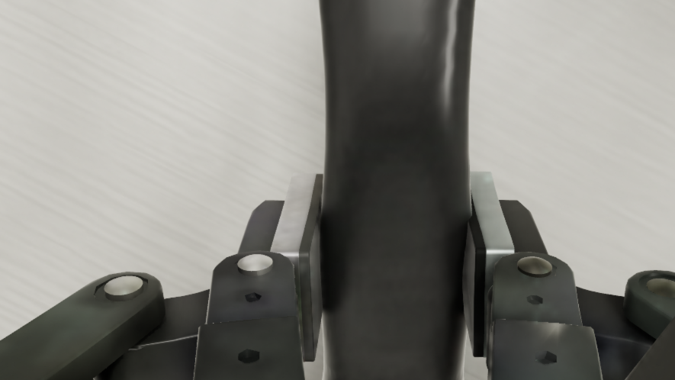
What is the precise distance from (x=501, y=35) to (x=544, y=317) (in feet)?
0.457

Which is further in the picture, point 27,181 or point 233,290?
point 27,181

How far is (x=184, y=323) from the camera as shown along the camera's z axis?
114 mm

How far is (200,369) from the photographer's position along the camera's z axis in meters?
0.087

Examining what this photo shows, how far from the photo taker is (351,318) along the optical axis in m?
0.145

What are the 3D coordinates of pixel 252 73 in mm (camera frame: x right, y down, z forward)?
(-26, -35, 233)

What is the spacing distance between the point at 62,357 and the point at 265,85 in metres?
0.145

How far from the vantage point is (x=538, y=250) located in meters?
0.131

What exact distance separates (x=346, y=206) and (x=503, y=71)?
0.373 feet

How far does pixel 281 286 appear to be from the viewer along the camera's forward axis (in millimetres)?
113

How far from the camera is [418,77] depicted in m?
0.121

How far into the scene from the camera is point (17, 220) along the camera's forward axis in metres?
0.246

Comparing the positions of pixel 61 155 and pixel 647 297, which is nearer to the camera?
pixel 647 297

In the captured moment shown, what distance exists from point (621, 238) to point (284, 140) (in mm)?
108

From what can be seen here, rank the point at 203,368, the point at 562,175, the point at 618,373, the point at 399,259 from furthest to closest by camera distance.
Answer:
the point at 562,175 → the point at 399,259 → the point at 618,373 → the point at 203,368

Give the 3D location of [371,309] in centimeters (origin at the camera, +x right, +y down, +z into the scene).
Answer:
(0.6, 2.2, 14.3)

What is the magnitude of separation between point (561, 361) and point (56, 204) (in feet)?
0.637

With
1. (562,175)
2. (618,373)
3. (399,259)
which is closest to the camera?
(618,373)

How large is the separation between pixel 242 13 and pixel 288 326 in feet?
0.505

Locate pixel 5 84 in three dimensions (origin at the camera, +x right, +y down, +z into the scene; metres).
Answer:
(-0.100, -0.032, 0.239)

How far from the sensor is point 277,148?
0.774ft

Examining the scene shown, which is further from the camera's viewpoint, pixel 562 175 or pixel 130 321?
pixel 562 175

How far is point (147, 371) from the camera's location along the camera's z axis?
0.366ft
